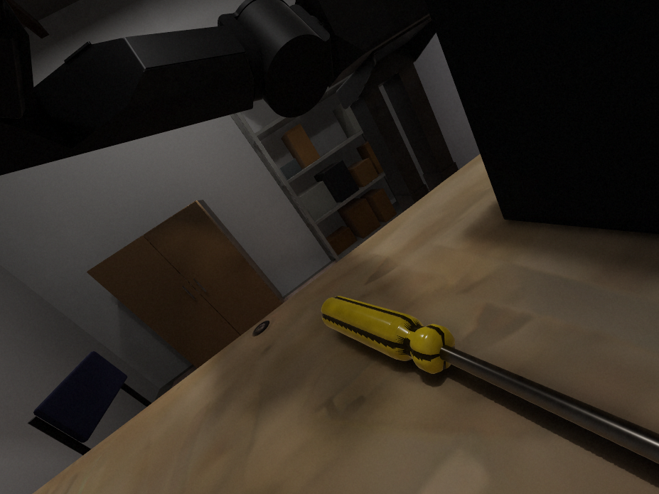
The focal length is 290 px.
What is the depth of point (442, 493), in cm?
6.6
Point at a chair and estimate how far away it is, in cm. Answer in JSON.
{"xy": [72, 403], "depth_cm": 101.7}
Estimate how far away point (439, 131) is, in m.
0.644
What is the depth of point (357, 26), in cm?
41.7
